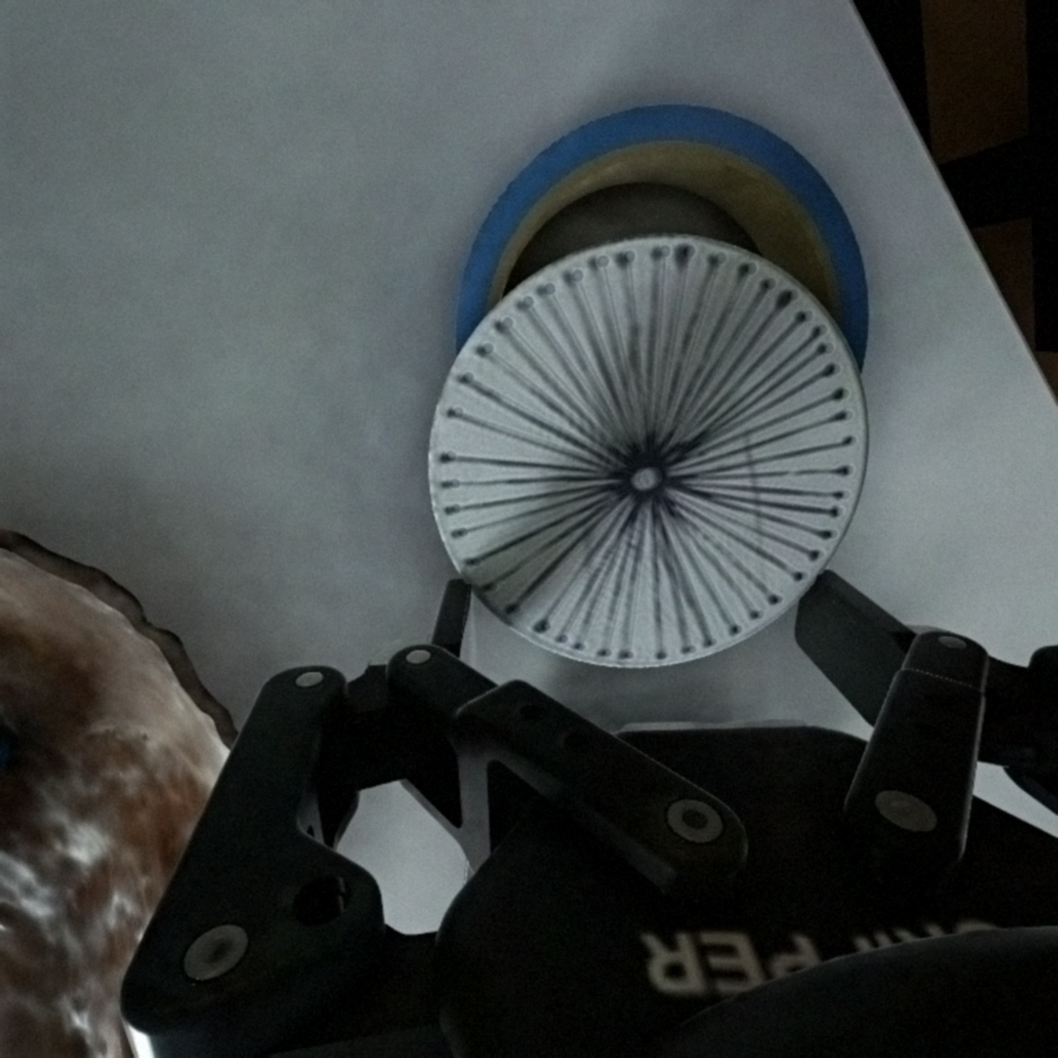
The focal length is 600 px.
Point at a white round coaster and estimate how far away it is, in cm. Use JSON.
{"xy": [633, 520], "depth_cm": 14.2}
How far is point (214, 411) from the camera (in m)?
0.16
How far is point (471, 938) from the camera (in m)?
0.06
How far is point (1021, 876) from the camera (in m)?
0.07
